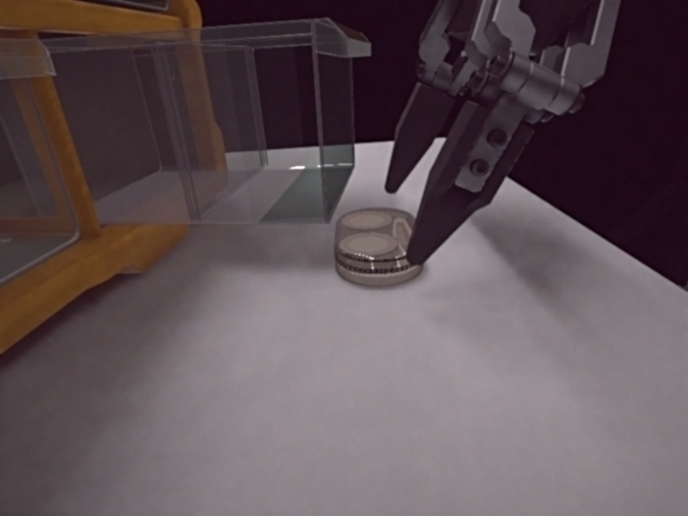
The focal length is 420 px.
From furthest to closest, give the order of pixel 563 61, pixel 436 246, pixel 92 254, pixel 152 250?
pixel 152 250, pixel 92 254, pixel 436 246, pixel 563 61

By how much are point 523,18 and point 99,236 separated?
0.609 feet

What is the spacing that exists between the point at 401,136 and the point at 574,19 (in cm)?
10.4

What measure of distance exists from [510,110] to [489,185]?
2.3cm

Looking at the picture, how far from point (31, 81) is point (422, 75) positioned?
6.82 inches

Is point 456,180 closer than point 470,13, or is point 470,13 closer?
point 456,180

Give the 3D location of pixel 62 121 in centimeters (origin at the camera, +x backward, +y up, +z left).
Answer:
(-16.9, 5.5, 11.4)

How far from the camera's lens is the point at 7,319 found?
0.141 meters

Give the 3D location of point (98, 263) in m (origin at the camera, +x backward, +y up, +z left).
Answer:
(-0.179, -0.002, 0.105)

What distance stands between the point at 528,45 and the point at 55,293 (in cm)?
18.3

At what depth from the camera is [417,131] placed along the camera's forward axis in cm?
22.8

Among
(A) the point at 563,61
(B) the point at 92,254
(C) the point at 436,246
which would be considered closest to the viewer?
(A) the point at 563,61

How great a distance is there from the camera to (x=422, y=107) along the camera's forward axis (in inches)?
8.75

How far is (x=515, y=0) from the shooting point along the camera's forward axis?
0.115 meters

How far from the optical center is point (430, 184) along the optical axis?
0.142 metres

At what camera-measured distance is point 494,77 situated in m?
0.117

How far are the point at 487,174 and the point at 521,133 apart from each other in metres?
0.015

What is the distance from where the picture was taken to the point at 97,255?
0.178 meters

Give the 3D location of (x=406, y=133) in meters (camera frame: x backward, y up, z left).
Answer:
(-0.228, 0.068, -0.034)

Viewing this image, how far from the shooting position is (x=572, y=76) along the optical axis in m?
0.116

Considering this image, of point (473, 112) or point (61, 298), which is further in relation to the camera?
point (61, 298)

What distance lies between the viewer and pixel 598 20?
4.75 inches

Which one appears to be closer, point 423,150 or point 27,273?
point 27,273
